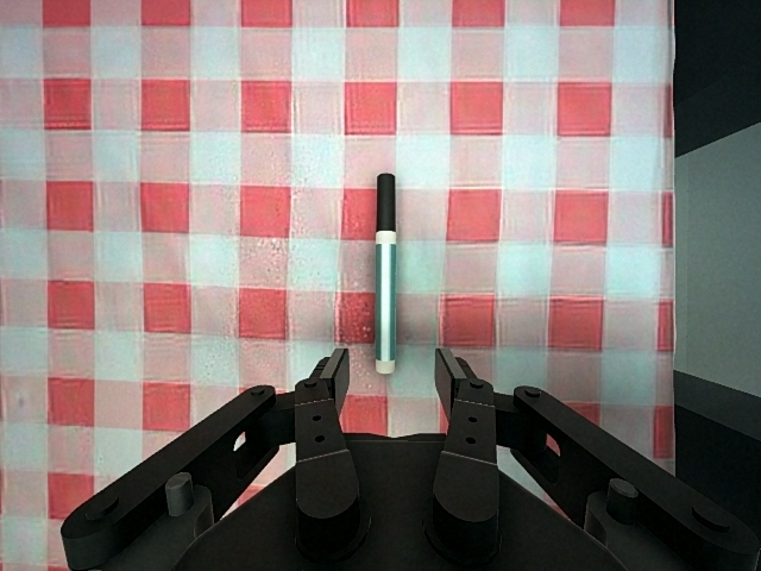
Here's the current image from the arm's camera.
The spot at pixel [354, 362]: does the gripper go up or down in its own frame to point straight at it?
Shift down.
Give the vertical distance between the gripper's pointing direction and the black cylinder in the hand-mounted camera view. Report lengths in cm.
A correction of 9.4 cm up.
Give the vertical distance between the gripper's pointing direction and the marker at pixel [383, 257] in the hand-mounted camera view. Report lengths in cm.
A correction of 5.5 cm up.
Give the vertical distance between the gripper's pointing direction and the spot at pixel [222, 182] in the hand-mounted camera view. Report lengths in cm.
A correction of 11.3 cm up.
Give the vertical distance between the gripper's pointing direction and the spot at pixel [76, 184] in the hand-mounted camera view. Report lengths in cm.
A correction of 11.2 cm up.
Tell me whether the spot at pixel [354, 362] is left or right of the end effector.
Left, no doubt.
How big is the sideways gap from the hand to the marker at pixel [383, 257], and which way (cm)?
0.6 cm to the left, more or less.
